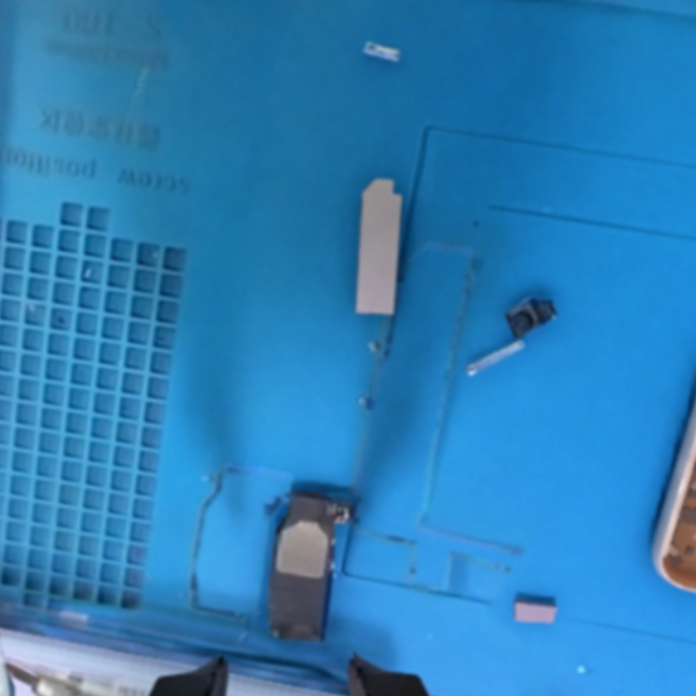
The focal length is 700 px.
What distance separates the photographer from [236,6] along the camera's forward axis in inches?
7.31

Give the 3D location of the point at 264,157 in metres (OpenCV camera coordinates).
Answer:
(-0.024, -0.055, 0.195)

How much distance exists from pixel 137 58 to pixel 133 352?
86 mm

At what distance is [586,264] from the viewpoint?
0.662ft

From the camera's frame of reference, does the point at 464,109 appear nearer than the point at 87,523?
Yes

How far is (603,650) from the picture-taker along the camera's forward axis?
0.748 feet

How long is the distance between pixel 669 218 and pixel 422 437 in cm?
9.2

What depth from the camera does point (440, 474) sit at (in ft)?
0.707

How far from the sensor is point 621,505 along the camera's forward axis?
218 mm

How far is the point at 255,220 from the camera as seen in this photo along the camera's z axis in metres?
0.199

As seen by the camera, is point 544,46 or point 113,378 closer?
point 544,46

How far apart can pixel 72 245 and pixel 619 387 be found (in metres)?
0.166

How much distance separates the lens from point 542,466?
8.46 inches

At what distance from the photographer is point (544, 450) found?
0.214 metres

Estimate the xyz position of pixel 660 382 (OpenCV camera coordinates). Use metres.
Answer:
(0.089, 0.009, 0.209)

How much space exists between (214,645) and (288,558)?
0.043 metres

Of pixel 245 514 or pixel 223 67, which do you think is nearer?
pixel 223 67
